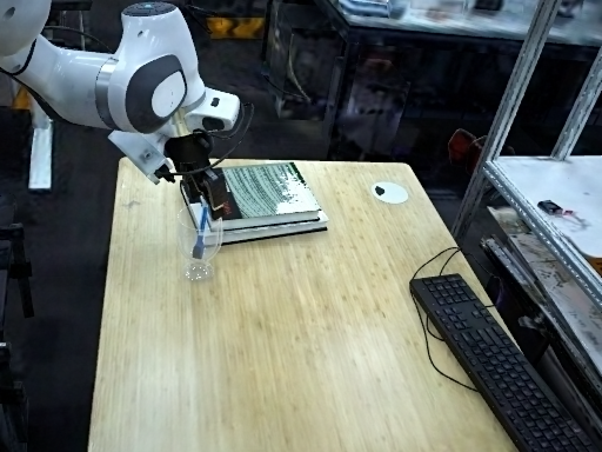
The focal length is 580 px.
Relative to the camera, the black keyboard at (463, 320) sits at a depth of 3.6 feet.
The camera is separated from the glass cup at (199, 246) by 3.4 feet.
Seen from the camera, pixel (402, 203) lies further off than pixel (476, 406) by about 1.5 feet.
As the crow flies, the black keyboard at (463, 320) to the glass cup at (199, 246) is 1.7 feet.
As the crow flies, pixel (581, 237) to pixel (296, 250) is 2.4 feet.
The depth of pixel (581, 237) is 4.7 feet.
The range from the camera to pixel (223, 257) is 3.9 feet.
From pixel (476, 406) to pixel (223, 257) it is 1.8 feet.
